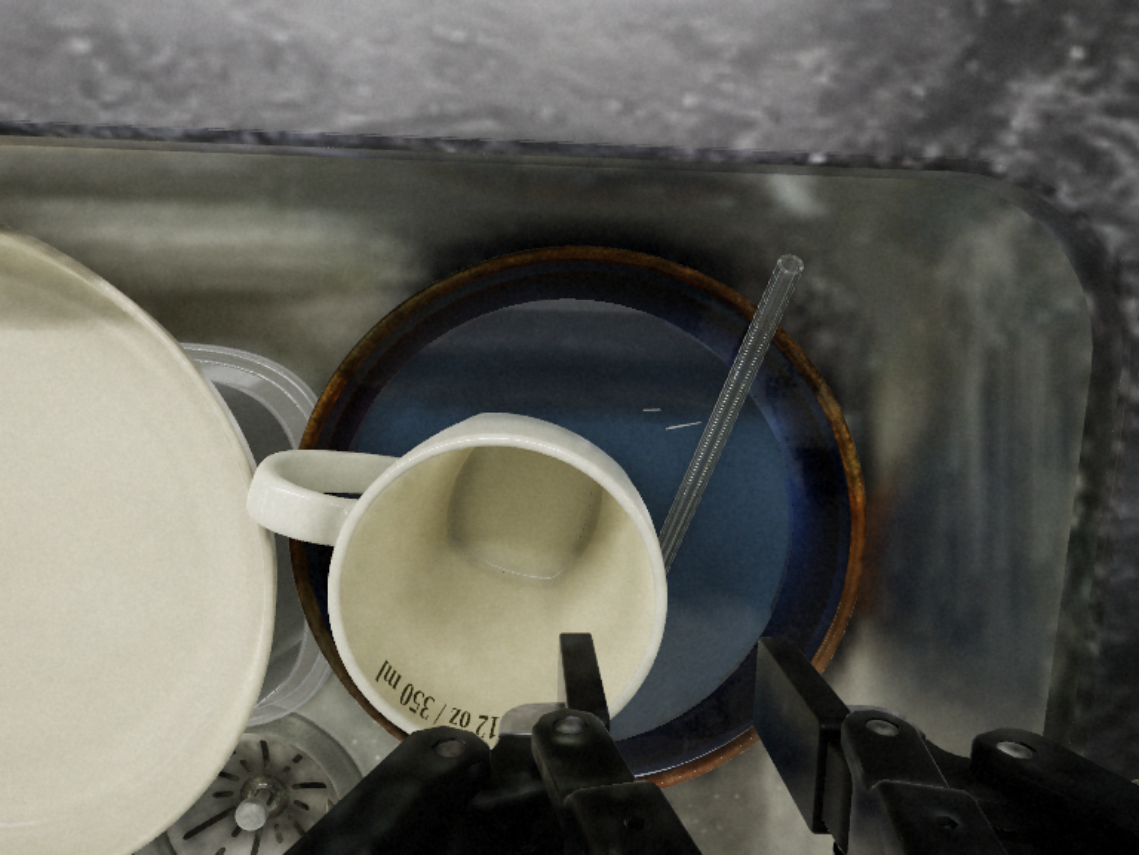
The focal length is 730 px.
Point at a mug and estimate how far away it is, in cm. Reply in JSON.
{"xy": [491, 633], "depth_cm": 26.6}
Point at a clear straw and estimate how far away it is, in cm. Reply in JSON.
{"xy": [764, 318], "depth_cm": 26.6}
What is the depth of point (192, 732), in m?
0.26
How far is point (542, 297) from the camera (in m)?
0.28
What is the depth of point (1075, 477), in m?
0.18
